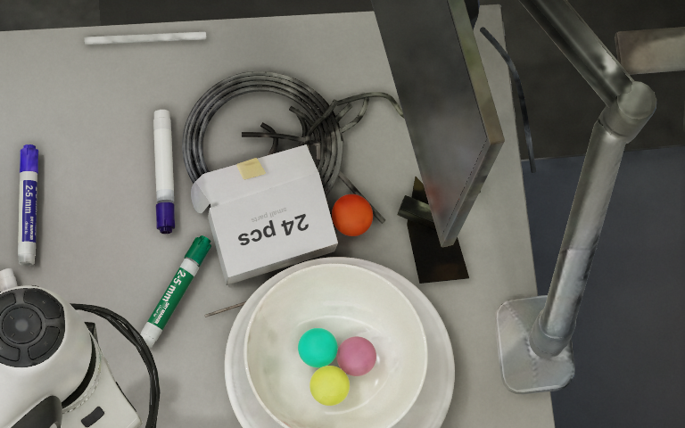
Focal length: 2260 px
Operator: Is the green ball near column 314, row 351 out past 5.1m from the camera?
(1) No (2) Yes
Robot: 1
Operator: Distance of the white small box near column 280, row 196 from the lens?
(1) 4.48m (2) 17.60m (3) 8.88m (4) 2.26m
Robot: 4
Operator: Estimate the camera's range to the white marker near column 160, row 171.
(1) 4.21m (2) 2.27m (3) 1.22m
Robot: 2
Operator: how far away is the coiled dark cable near column 237, row 85 from the camera in this shot
(1) 4.12m (2) 2.31m
Robot: 2
Operator: I'd like the distance from the camera to the green marker near column 151, row 333.
(1) 1.18m (2) 2.22m
Robot: 2
Operator: What distance is the orange ball near column 353, row 210 from the camera at?
(1) 1.25m (2) 2.27m
Robot: 2
Operator: Can you tell if point column 577, row 383 is more than 6m away from the camera?
(1) Yes (2) No
Robot: 2
Operator: distance camera point column 100, row 394
(1) 3.26m (2) 1.94m (3) 9.23m (4) 5.49m
Robot: 2
